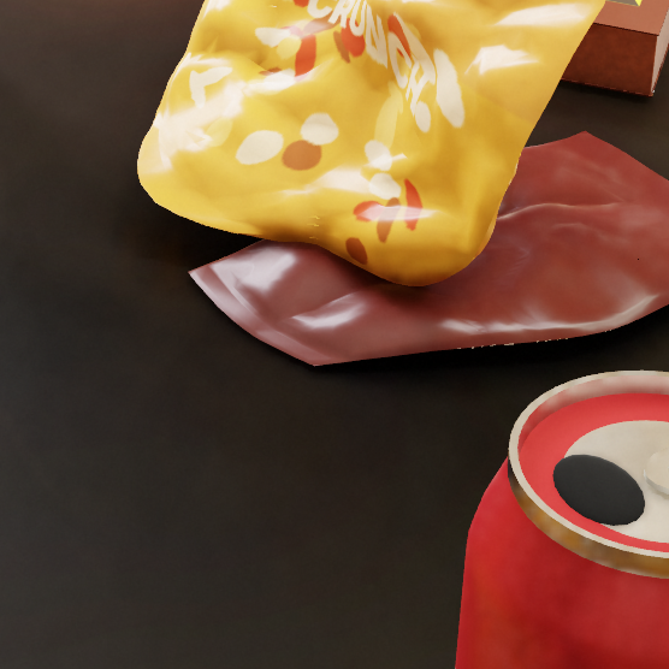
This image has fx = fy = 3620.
Q1. Compare the spot at (x=331, y=596) with the spot at (x=650, y=522): which one is closer to the camera? Answer in a sentence.
A1. I'd say the spot at (x=650, y=522).

Q2. Which is closer: the spot at (x=23, y=400), the spot at (x=664, y=516)? Tell me briefly.
A2. the spot at (x=664, y=516)

Q3. Which has the larger distance to the camera, the spot at (x=568, y=455) or the spot at (x=567, y=361)? Answer in a sentence.
A3. The spot at (x=567, y=361) lies farther out.

Q4. Can you tell how far the spot at (x=615, y=585) is from the camera (inches)? Answer in a sentence.
A4. The depth is 24.3 inches.

Q5. Distance, the spot at (x=23, y=400) to the spot at (x=650, y=522) (inches)? Tell me briefly.
A5. Approximately 9.9 inches.

